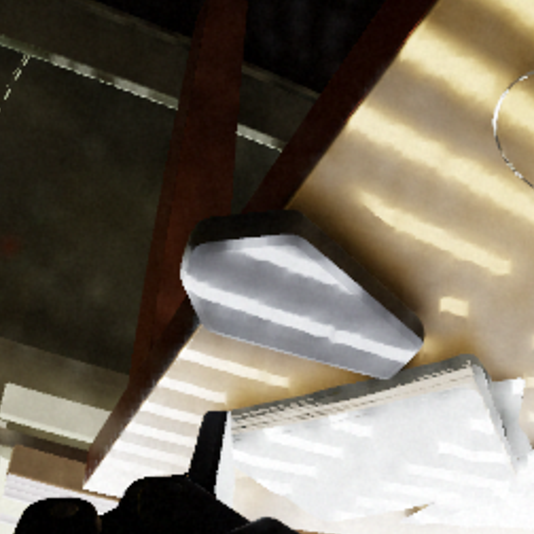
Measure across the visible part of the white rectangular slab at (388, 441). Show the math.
Real size ≈ 17.0 cm
Edge pixels: (245, 473), (518, 413)
Size in the image = √((518 − 245)² + (473 − 413)²) = 280 px
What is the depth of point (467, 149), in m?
0.215
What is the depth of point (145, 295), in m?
0.559
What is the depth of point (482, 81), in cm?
19.4
